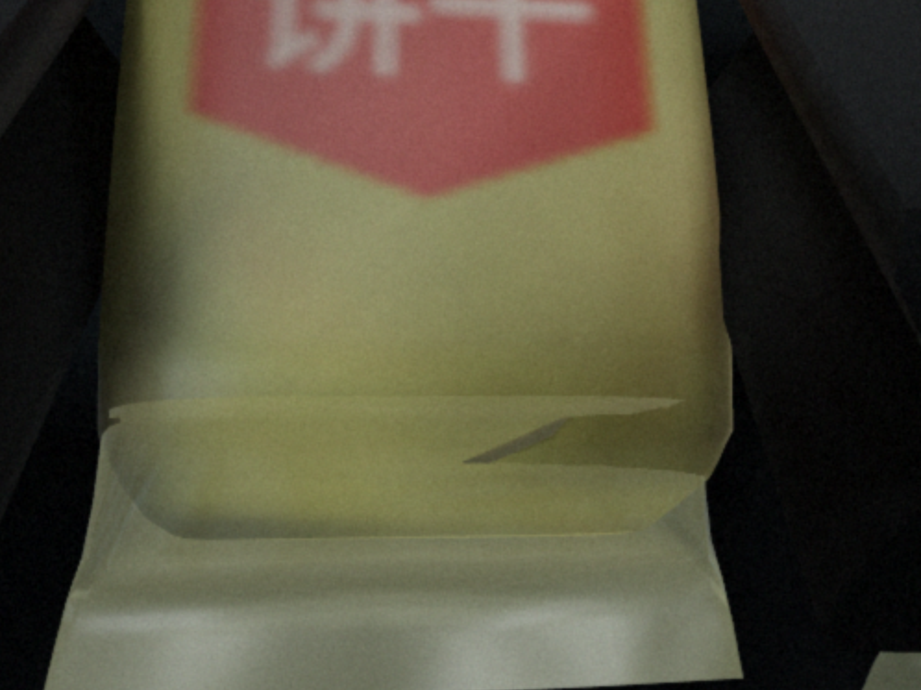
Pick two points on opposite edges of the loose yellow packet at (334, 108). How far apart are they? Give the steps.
True span ≈ 3.6 cm
Edge pixels: (116, 114), (708, 100)
Span in pixels = √((708 - 116)² + (114 - 100)²) = 592 px
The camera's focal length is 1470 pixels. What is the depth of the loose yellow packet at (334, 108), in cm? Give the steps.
Depth = focal length × true span / span in pixels = 1470 × 3.6 / 592 = 8.9 cm
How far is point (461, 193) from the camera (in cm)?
8.7
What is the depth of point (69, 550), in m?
0.13
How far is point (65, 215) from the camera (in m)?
0.09
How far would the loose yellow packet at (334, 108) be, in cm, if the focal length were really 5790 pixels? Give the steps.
Depth = focal length × true span / span in pixels = 5790 × 3.6 / 592 = 35.2 cm
